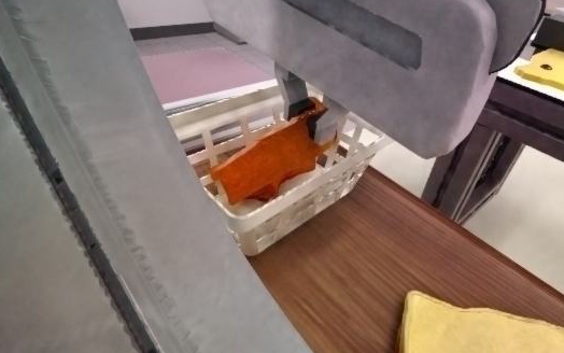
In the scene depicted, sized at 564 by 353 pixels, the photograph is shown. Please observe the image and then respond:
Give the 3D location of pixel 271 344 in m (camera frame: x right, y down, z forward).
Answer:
(-0.002, 0.044, 0.088)

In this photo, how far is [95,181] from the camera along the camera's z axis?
0.305ft

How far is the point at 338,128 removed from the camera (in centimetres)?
27.2

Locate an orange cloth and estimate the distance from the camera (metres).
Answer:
(263,182), 0.224 metres

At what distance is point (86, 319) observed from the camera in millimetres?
71

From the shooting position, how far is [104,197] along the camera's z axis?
0.093m

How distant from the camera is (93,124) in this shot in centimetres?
9.9

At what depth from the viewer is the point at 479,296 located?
0.636 feet

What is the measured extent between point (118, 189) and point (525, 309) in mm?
230

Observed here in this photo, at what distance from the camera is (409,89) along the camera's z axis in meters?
0.150

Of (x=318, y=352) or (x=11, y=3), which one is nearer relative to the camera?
(x=11, y=3)

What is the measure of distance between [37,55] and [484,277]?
0.811 ft

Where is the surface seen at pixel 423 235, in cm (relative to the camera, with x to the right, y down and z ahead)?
(10.8, 4.4, 23.5)

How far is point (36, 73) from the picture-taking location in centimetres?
8.8

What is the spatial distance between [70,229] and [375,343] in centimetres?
15.6

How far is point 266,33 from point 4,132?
6.34 inches

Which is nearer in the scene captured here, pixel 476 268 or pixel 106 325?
pixel 106 325

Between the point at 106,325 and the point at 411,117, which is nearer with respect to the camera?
the point at 106,325
